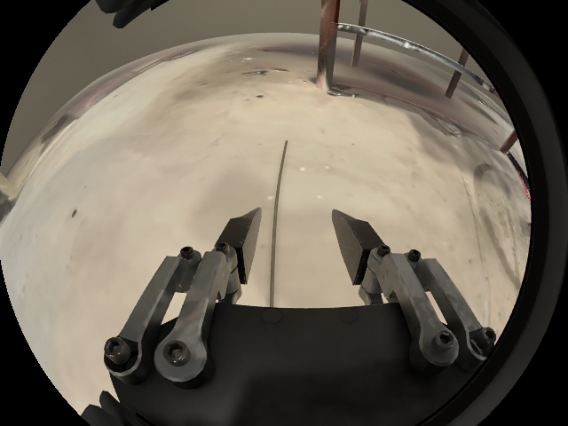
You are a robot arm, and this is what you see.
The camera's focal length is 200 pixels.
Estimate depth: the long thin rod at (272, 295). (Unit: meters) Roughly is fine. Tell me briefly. The distance from the camera to the long thin rod at (272, 295) is 0.28 meters.
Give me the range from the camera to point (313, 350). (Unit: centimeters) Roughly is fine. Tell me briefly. Point (313, 350) sits 4 centimeters from the camera.
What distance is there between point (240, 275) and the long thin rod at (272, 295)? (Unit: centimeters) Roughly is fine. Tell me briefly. Straight-line distance, point (240, 275) to the long thin rod at (272, 295): 22 centimeters.
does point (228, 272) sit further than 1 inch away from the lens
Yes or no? yes
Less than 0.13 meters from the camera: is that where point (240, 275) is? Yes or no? yes
